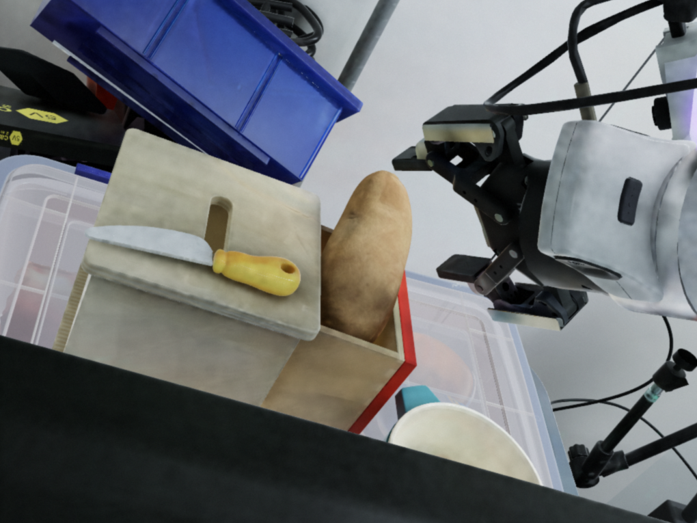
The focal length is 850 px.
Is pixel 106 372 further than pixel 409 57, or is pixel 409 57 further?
pixel 409 57

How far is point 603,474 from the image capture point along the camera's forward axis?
1.065 metres

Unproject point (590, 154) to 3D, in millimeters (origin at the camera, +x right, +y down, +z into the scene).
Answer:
(108, -48, 378)

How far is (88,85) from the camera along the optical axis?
40.00 inches

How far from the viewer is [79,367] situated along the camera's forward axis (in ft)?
0.860

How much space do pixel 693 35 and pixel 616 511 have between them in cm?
26.8

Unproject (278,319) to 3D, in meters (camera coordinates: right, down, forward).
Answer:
(-0.042, 0.035, 0.514)

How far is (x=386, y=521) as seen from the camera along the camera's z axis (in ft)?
0.883

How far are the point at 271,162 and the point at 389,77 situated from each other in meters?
0.419

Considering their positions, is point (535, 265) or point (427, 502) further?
point (535, 265)

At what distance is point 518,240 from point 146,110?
0.570m

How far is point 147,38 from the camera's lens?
0.857 meters

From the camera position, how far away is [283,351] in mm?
539

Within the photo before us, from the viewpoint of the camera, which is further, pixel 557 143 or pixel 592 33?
pixel 592 33

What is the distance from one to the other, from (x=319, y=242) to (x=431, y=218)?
36.24 inches

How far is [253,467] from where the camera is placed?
0.262m

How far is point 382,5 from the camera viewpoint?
1127mm

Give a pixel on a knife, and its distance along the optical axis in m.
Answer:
[270,280], 0.516 m
